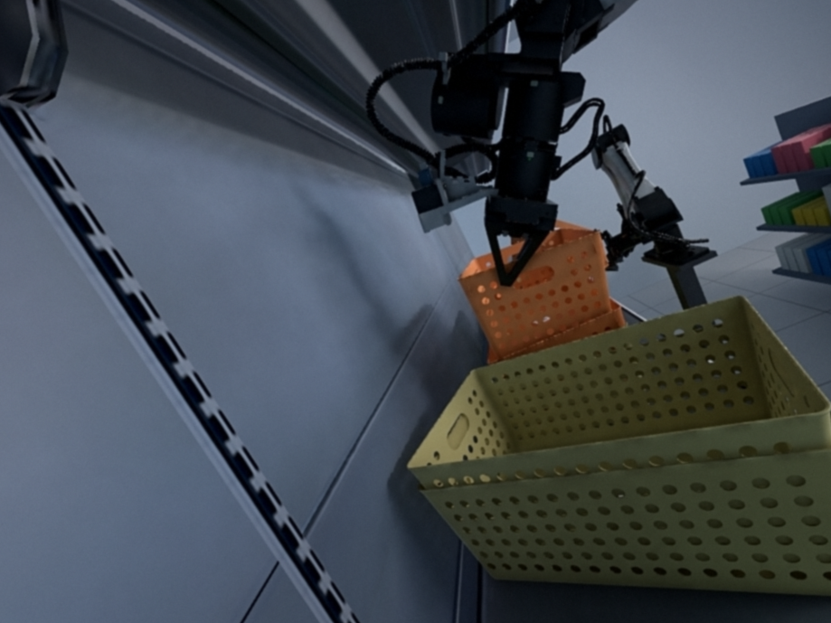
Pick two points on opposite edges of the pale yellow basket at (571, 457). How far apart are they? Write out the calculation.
True span ≈ 29.2 cm
Opposite edges: (447, 405), (803, 370)
Span in the image = sqrt((803 - 447)^2 + (405 - 370)^2) = 358 px
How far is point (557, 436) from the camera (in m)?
0.43
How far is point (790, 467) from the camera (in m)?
0.20
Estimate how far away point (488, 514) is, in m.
0.30
